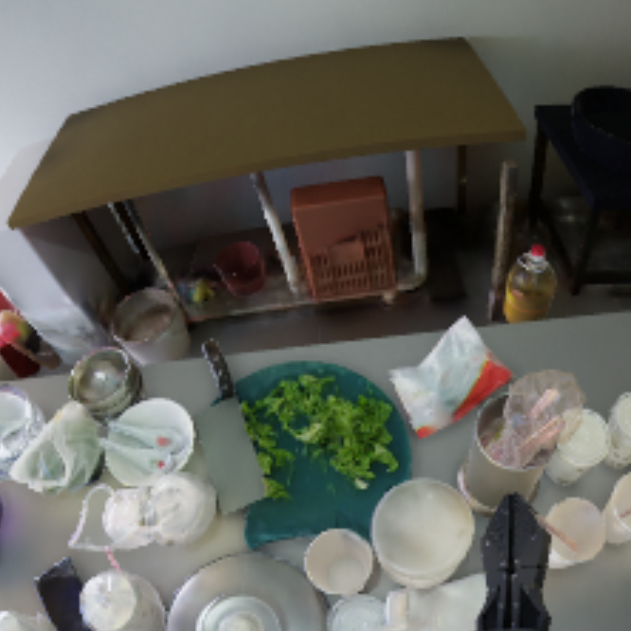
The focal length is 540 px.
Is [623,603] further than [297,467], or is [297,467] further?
[297,467]

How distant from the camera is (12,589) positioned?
2.237 ft

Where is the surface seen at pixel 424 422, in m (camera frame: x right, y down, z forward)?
(0.160, 0.152, 0.757)

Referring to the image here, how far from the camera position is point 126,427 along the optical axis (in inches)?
31.56

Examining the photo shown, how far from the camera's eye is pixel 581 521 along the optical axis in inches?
23.09

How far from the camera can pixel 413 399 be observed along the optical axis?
76.1cm

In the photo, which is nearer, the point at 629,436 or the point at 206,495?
the point at 629,436

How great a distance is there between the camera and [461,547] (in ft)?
1.804

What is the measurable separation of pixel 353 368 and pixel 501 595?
484 millimetres

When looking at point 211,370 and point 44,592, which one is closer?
point 44,592

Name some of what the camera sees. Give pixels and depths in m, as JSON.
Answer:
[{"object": "domed steel saucepan lid", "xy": [251, 609], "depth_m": 0.601}]

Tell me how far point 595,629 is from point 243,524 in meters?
0.509

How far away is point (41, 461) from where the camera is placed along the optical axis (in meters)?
0.741

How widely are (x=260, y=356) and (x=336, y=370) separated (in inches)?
5.53

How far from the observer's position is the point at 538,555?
0.411m

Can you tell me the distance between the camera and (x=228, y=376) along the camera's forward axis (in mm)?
850

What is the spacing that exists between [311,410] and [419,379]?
16.9 cm

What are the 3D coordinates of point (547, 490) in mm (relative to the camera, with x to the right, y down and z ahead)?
(326, 235, 671)
